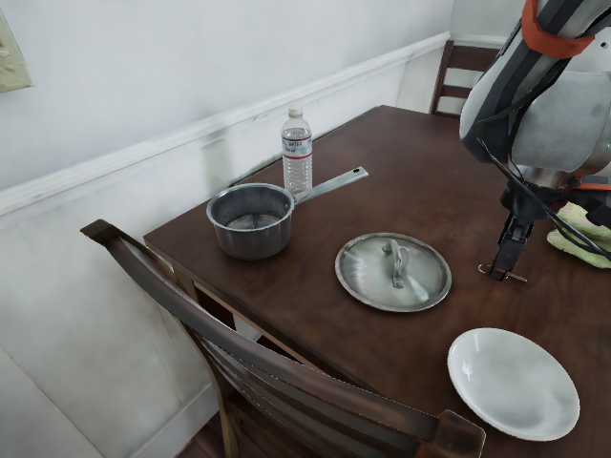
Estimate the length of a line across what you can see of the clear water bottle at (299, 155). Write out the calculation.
True span: about 6.2 cm
Opposite edges: (282, 157), (312, 155)
Span in the image = sqrt((312 - 282)^2 + (157 - 155)^2) = 30 px
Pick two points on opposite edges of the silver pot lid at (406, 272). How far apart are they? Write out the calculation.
True span: about 18.9 cm
Opposite edges: (336, 272), (450, 272)
Span in the image = 450 - 336 = 114 px
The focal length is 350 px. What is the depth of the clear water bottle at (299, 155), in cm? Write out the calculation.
Distance = focal length * true span / span in the image = 350 * 6.2 / 30 = 72.3 cm
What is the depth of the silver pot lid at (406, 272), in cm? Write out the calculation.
Distance = focal length * true span / span in the image = 350 * 18.9 / 114 = 58.0 cm
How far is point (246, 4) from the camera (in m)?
0.709
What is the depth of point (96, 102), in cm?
56.0
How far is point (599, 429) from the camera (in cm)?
39.0
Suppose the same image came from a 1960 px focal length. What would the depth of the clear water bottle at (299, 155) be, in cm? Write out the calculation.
Distance = focal length * true span / span in the image = 1960 * 6.2 / 30 = 405.1 cm
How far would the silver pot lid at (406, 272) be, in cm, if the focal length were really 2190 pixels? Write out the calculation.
Distance = focal length * true span / span in the image = 2190 * 18.9 / 114 = 363.1 cm
